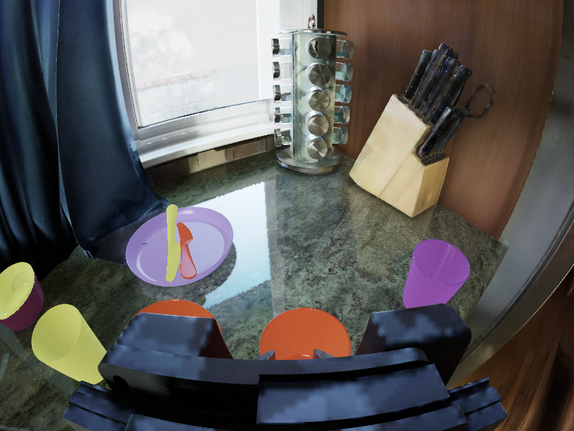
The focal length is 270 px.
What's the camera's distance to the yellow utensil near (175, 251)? That's 39.9 centimetres.
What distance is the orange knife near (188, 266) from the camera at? About 35.1 centimetres.
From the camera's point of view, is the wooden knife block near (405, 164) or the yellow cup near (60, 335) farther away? Probably the wooden knife block.
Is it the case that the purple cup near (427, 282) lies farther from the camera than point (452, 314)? Yes.
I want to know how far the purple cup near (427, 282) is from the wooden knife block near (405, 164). Estimated: 25.9 centimetres.
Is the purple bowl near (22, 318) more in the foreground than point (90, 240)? Yes.
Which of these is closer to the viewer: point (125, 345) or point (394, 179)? Point (125, 345) is the nearer one.
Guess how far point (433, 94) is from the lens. Close to 35.4 centimetres.
